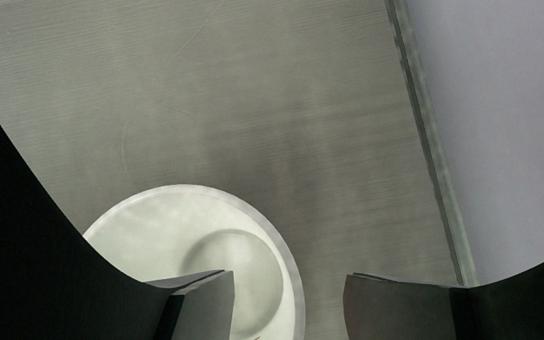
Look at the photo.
(1) Tell me the sideways offset of the spot at <146, 139> relative to the end effector.
[A] 9.0 centimeters right
[B] 9.0 centimeters left
Solution: B
(2) Is the spot at <445, 156> inside 10 centimeters of the manipulator's finger tips?
[A] No
[B] Yes
Solution: A
(3) For alignment with the spot at <38, 121>, would you move the gripper left or right?
[A] right
[B] left
Solution: B
